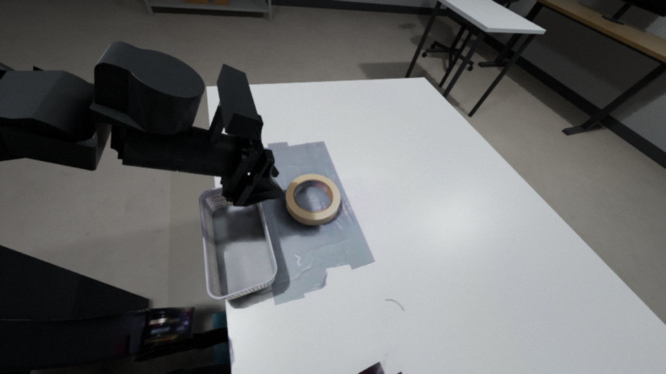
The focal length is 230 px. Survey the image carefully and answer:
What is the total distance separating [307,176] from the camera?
18.98 inches

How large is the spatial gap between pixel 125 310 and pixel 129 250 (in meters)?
0.362

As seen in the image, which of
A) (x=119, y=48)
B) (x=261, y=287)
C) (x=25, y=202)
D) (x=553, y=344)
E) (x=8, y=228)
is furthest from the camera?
(x=25, y=202)

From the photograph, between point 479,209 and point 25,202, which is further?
point 25,202

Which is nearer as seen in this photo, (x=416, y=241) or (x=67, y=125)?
(x=67, y=125)

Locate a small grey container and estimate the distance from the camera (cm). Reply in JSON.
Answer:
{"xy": [245, 263], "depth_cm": 38.2}

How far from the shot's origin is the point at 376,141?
2.033 feet

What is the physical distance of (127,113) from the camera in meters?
0.200

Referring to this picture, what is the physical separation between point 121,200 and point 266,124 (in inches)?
44.23

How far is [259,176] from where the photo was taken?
0.945 feet

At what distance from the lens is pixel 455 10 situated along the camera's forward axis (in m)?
1.580

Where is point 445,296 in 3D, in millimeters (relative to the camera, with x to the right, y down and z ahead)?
(201, 196, 407)

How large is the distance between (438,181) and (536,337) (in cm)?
33.7

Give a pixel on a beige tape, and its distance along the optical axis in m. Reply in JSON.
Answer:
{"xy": [311, 180], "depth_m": 0.480}

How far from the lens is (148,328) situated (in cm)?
48.3

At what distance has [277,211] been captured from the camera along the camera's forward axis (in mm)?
451

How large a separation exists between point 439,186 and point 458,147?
7.43 inches

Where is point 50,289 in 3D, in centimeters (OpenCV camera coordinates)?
(-67.9, 24.8, 54.5)

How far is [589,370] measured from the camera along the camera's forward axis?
374 mm
